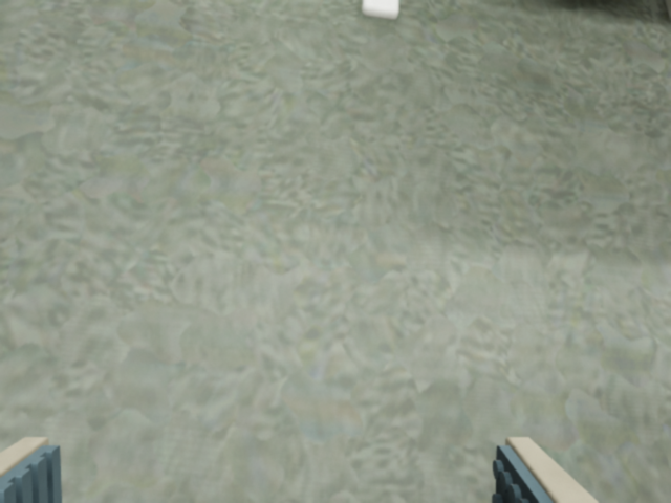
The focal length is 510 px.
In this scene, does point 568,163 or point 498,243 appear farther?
point 568,163

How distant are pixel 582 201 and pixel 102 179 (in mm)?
679

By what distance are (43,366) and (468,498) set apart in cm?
50.0

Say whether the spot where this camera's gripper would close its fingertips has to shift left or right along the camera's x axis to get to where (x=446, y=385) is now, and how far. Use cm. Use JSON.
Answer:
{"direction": "right", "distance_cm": 14.7}

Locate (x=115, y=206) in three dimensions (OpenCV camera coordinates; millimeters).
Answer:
(-279, -57, 642)

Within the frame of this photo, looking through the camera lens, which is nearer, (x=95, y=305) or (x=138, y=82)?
(x=95, y=305)

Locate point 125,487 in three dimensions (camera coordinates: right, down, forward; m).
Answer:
(-0.220, 0.247, 0.529)

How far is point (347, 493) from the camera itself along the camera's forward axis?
0.560 m

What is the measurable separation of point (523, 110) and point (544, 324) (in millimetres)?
349

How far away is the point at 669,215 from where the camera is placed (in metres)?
0.773

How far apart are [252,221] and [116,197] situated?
17.4cm

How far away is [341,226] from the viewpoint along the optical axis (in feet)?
2.232

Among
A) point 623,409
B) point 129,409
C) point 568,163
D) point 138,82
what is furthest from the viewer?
point 568,163

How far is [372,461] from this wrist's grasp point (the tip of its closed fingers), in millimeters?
515

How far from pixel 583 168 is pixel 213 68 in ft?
1.908

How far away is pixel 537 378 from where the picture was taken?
2.109ft

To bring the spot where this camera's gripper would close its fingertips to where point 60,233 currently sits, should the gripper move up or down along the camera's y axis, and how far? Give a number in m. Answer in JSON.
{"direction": "up", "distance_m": 0.065}

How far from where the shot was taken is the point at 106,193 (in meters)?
0.647

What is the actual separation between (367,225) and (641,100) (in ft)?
1.801

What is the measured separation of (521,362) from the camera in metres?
0.648

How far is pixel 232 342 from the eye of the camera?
0.602 meters

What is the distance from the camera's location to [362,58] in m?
0.795

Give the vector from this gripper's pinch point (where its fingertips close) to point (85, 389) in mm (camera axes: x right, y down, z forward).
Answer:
(-266, 109, 455)

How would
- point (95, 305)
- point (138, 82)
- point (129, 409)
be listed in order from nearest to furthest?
point (129, 409) < point (95, 305) < point (138, 82)

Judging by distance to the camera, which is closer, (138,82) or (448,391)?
(448,391)

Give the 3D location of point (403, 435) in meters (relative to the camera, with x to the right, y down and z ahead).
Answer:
(0.079, 0.215, 0.592)

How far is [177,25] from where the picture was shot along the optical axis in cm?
76.4
